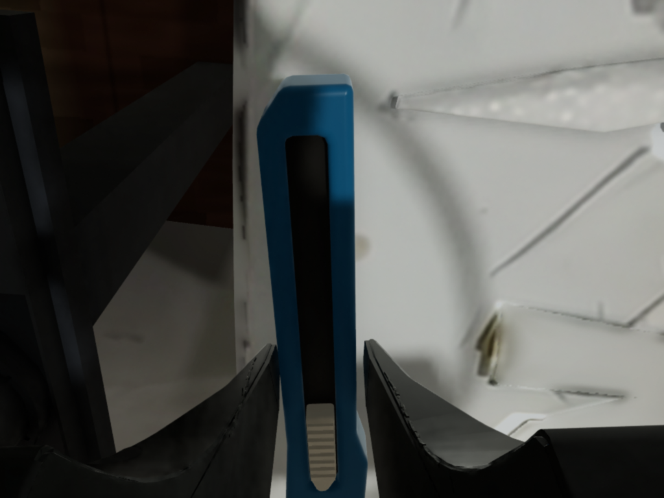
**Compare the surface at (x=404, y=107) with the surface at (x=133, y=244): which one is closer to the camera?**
the surface at (x=404, y=107)

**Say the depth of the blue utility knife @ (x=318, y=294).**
~126 mm

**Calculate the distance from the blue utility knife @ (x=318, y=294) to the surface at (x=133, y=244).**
~190 mm

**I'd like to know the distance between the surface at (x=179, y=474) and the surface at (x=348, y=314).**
~68 mm

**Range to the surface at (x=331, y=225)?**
~113 mm

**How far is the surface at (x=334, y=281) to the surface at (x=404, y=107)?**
~52 mm

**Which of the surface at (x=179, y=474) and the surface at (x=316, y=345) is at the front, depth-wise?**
the surface at (x=179, y=474)

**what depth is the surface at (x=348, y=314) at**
~124 mm

